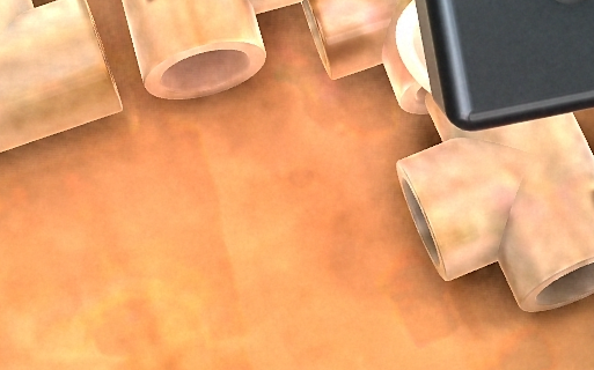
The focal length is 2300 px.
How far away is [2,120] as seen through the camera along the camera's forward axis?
59.9 centimetres

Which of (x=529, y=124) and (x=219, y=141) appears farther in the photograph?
(x=219, y=141)

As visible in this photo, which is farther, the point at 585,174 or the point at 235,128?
the point at 235,128

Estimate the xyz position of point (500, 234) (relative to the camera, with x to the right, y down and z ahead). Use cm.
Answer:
(5.1, 1.2, 57.8)

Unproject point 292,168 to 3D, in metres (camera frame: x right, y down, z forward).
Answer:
(-0.001, -0.004, 0.616)

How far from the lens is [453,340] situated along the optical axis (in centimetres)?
59.6

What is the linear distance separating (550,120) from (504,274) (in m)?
0.04

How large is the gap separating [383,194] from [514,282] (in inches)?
2.00

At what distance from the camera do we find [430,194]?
575mm

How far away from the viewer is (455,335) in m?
0.60

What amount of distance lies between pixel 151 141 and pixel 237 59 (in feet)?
0.11

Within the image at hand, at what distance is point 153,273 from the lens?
609 millimetres

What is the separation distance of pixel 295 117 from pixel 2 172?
0.08 meters

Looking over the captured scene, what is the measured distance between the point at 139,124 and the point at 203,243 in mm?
39

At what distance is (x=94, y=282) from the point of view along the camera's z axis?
0.61 metres

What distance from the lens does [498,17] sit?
1.079ft

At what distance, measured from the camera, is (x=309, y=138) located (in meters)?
0.62

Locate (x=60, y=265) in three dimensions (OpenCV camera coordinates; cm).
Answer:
(-6.3, 2.1, 61.2)

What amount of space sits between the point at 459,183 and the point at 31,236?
119 mm

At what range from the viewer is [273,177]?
2.019 ft

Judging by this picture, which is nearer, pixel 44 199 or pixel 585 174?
pixel 585 174
